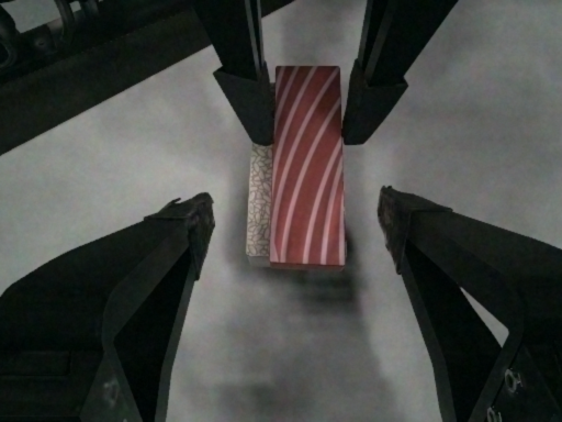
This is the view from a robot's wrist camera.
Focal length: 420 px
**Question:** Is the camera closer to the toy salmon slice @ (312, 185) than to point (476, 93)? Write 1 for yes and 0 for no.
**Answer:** 1

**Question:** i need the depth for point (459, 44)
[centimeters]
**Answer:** The depth is 20.0cm.

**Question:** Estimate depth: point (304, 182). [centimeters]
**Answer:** Around 14.2cm.

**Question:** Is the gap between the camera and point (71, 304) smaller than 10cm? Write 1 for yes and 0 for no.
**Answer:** 1

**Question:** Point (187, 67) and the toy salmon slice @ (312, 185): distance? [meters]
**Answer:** I'd say 0.100m.

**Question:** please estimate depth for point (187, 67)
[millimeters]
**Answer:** I'd say 200mm.

